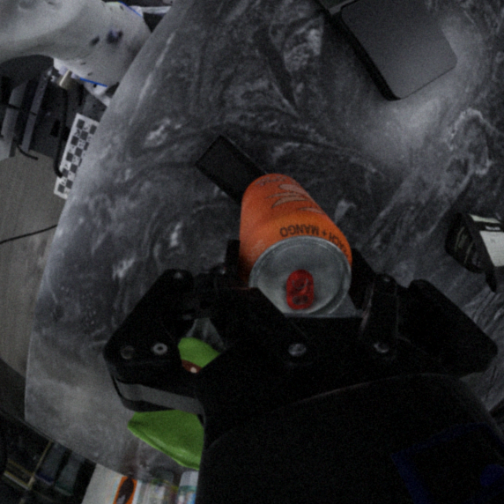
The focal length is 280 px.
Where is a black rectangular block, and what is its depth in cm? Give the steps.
Position in the image: (239, 167)
Edges: (216, 185), (245, 152)
Span in pixels = sqrt((245 - 216)^2 + (185 - 152)^2) = 44 px
True span: about 4.8 cm
Distance = focal length * true span / span in pixels = 280 * 4.8 / 44 = 30.5 cm
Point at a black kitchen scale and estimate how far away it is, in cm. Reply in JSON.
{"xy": [383, 11], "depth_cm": 22.6}
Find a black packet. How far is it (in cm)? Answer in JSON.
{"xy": [500, 261], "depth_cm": 25.5}
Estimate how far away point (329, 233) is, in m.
0.137
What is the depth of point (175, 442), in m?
0.235
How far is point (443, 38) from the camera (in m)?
0.229
